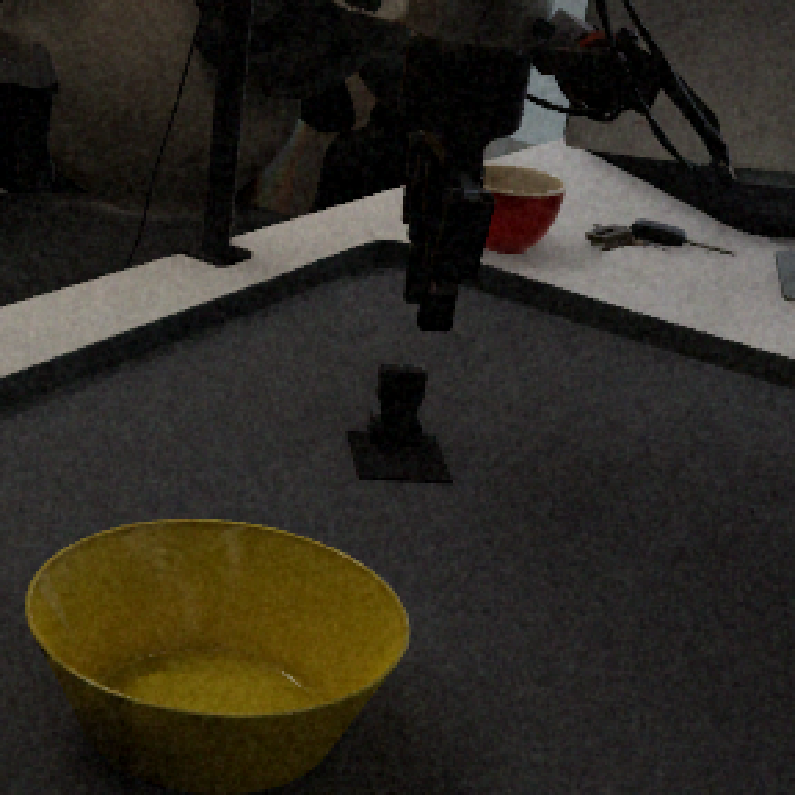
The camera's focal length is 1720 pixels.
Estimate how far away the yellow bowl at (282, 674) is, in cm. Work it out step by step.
Physical size ≈ 16.3 cm
Opposite edges: (47, 656), (402, 656)
Size in pixels = 402 - 47 = 355 px
Depth = focal length * physical size / size in pixels = 1720 * 16.3 / 355 = 79.0 cm
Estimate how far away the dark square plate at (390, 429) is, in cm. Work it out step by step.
Physical size ≈ 5.0 cm
Opposite edges: (348, 439), (422, 422)
Size in pixels = sqrt((422 - 348)^2 + (439 - 422)^2) = 76 px
Depth = focal length * physical size / size in pixels = 1720 * 5.0 / 76 = 113.2 cm
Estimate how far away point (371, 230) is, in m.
1.575
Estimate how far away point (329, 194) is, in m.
2.458
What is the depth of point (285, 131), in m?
2.455
